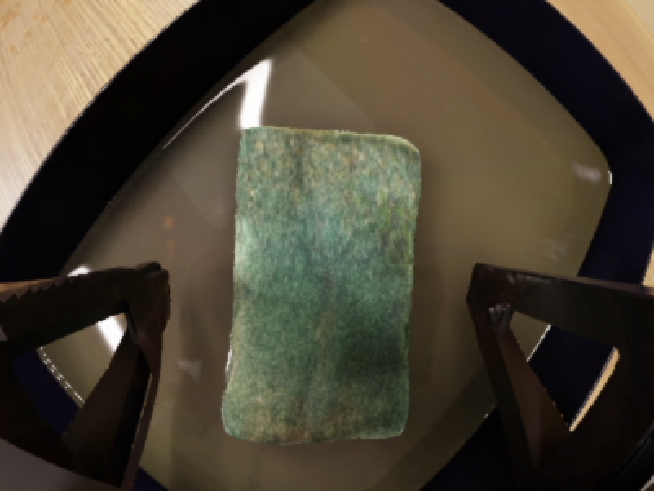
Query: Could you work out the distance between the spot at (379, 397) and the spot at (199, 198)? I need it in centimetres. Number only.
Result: 9
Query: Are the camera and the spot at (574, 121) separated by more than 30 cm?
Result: Nope
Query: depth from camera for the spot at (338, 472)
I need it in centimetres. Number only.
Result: 11
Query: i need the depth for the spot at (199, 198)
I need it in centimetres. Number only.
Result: 11
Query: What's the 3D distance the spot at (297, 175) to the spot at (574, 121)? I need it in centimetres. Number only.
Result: 14
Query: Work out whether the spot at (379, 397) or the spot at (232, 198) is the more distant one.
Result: spot at (232, 198)
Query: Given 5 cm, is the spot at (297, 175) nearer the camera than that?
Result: Nope
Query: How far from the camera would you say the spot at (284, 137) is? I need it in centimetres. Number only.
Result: 9
